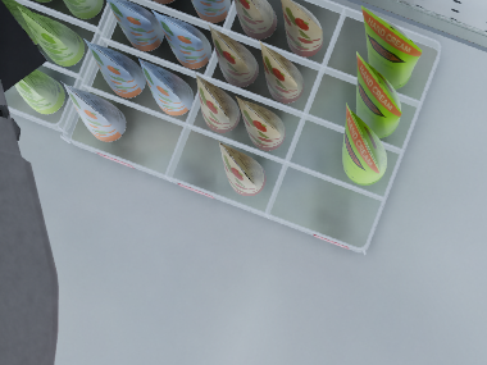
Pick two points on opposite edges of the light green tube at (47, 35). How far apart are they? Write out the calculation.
True size ≈ 1.8 cm
Edges: (39, 43), (60, 23)
Size in the image = √((60 - 39)² + (43 - 23)²) = 29 px
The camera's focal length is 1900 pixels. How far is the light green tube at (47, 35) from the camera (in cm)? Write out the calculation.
Depth = focal length × true size / size in the image = 1900 × 1.8 / 29 = 117.9 cm
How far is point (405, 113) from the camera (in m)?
1.27
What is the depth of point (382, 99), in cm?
112.9
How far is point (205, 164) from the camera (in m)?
1.27
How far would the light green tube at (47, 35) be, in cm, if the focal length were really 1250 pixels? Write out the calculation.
Depth = focal length × true size / size in the image = 1250 × 1.8 / 29 = 77.6 cm
